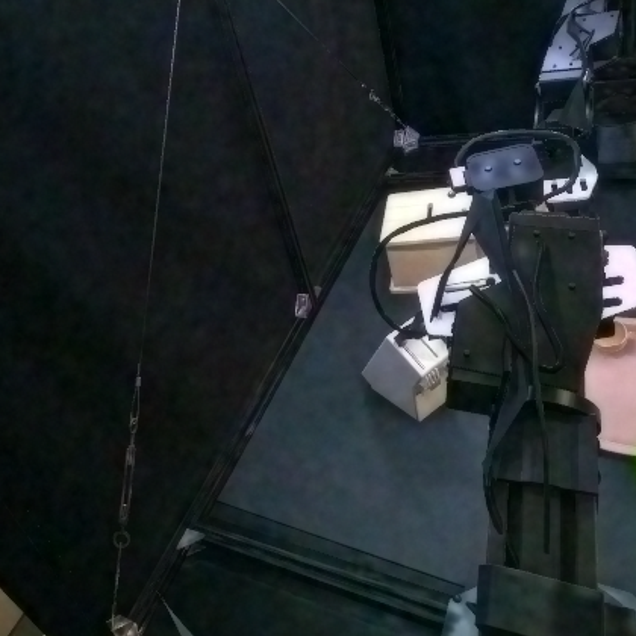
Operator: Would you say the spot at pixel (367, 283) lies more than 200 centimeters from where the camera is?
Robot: nope
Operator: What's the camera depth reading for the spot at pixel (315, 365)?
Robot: 98.7 centimeters
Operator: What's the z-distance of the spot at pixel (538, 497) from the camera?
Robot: 29.0 centimeters
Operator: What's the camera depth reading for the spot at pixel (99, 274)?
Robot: 62.5 centimeters
